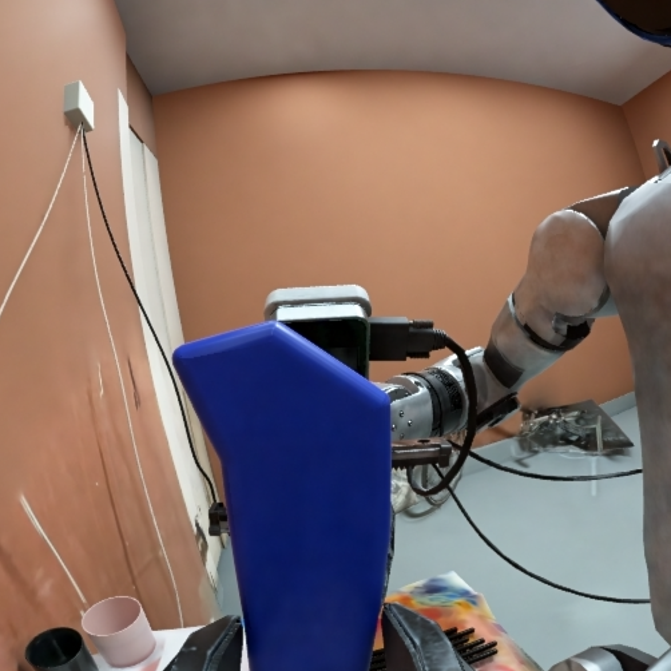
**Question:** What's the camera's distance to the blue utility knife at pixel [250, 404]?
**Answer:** 7.3 centimetres

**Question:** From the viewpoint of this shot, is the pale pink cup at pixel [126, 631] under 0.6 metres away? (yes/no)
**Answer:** Yes

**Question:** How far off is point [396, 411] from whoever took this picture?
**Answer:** 27.7 centimetres

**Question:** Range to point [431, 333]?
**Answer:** 18.0 centimetres

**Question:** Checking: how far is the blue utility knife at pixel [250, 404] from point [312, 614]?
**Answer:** 4.9 centimetres

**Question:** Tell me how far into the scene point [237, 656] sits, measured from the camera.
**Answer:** 6.7 centimetres

